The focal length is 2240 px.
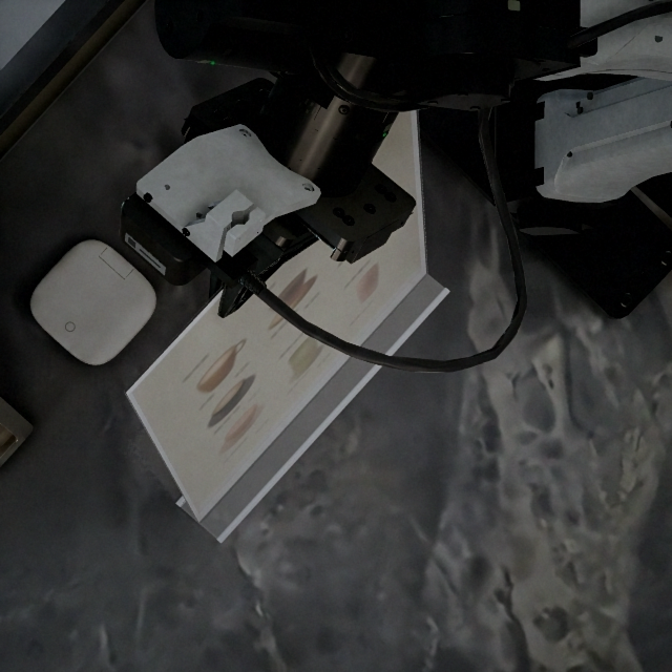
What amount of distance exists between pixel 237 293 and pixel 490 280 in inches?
16.42

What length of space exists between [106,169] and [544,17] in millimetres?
554

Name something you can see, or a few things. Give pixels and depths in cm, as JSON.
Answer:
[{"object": "white rounded square", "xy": [107, 316], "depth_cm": 144.3}]

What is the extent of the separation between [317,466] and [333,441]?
0.02 m

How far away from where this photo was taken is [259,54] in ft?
3.15

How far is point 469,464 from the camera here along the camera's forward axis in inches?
57.70

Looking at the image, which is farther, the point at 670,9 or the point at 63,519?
the point at 63,519

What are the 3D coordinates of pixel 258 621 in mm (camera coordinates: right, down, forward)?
(-50, 184, 1445)

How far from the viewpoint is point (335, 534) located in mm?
1454

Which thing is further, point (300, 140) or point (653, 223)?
point (653, 223)

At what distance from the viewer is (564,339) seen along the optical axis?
1478 millimetres

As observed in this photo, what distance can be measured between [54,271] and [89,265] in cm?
2.3

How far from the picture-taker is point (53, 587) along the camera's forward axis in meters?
1.44

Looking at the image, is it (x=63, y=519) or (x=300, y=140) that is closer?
(x=300, y=140)

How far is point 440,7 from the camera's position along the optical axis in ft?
3.03

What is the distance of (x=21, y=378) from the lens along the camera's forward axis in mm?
1444

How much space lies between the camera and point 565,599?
1464 millimetres

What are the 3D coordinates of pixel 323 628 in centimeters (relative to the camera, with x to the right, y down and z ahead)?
(-0.8, 18.9, 144.9)
